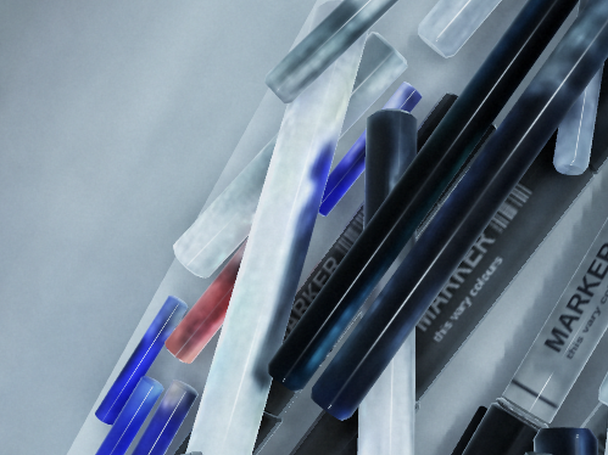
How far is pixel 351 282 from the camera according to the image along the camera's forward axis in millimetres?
190

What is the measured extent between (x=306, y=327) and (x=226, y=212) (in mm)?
59

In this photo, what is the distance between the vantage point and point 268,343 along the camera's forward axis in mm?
208

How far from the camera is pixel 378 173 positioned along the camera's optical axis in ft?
0.673

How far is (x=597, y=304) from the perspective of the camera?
19.0cm

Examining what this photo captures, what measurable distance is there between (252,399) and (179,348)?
41 millimetres

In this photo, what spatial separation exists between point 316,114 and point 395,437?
7.6cm

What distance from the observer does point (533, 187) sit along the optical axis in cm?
19.9

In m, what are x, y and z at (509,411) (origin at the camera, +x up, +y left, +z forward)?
(-0.037, -0.041, 0.191)

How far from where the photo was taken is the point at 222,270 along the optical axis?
0.242 metres

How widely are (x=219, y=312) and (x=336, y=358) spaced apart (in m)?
0.060

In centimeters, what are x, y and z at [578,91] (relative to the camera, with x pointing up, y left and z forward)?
(2.7, -5.4, 18.7)

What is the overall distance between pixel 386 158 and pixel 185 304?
0.076 meters

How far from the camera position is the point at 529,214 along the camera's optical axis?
198mm

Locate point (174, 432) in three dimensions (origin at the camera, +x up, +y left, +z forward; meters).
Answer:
(-0.052, 0.033, 0.240)

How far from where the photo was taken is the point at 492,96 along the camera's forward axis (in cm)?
19.2

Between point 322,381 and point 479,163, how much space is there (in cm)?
5.3

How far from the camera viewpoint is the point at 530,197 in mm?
199
